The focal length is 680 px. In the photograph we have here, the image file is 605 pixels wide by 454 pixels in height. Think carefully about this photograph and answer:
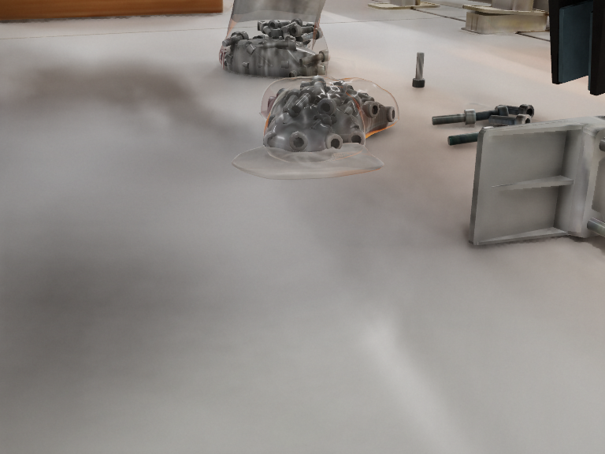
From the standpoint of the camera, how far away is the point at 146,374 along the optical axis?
19.0cm

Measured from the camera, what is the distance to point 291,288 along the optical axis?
23.5cm

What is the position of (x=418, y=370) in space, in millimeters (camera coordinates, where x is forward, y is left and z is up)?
(192, -33, -41)

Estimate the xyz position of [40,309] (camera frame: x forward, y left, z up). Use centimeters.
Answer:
(22.2, 8.6, -2.7)

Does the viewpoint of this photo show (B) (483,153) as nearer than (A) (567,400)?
No

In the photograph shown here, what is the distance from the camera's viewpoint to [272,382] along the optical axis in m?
0.19

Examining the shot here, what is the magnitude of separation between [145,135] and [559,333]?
0.28m

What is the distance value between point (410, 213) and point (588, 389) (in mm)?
126

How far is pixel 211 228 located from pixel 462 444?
0.15 metres

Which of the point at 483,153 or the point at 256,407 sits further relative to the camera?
the point at 483,153

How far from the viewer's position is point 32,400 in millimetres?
180

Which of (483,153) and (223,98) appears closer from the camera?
(483,153)

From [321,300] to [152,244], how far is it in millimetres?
78

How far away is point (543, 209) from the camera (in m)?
0.27

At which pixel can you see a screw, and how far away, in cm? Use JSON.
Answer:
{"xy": [466, 116], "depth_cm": 41.7}

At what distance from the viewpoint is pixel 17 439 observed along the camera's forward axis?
167mm

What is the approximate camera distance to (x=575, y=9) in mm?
339

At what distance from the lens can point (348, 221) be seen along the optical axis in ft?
0.95
